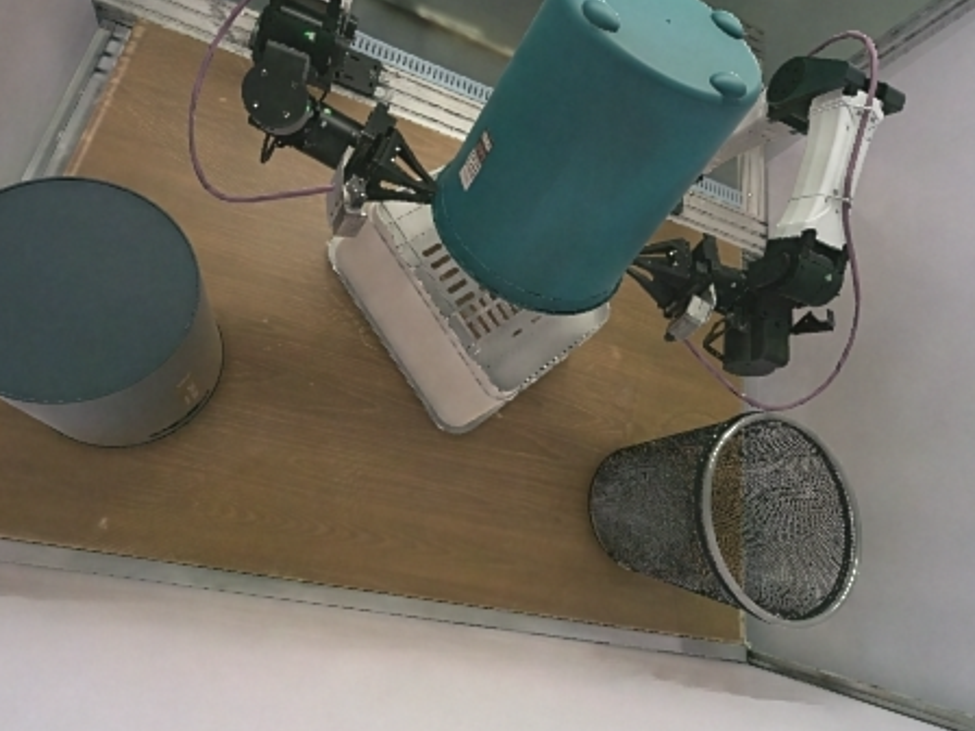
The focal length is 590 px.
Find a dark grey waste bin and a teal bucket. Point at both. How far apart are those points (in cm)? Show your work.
Dark grey waste bin: pixel (11, 318), depth ≈ 45.2 cm
Teal bucket: pixel (610, 101), depth ≈ 44.8 cm
Gap in the image plane ≈ 49.0 cm
Depth gap = 45.2 - 44.8 = 0.4 cm
Straight-line distance = √(gap in the image plane² + depth gap²) = √(49.0² + 0.4²) = 49.0 cm
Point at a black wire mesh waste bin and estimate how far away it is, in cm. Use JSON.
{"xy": [708, 560], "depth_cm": 63.7}
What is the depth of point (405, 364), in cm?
84.4
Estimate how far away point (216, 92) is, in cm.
86.3
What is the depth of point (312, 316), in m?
0.82
